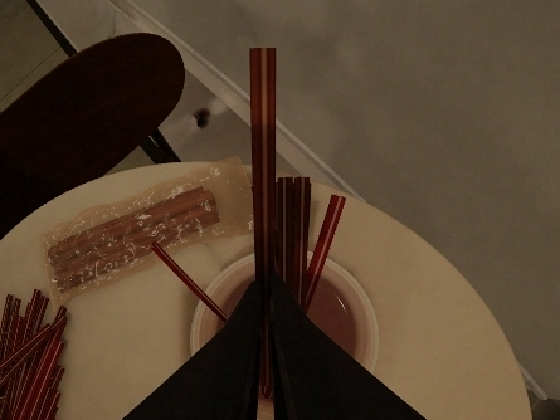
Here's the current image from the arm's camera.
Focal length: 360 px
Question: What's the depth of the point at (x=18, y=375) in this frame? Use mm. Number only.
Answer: 191

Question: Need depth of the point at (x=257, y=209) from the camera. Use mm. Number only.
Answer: 97

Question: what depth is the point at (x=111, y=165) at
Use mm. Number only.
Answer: 542

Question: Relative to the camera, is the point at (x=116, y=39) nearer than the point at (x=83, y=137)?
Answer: yes

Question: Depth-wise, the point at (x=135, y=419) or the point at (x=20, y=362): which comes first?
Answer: point at (x=135, y=419)

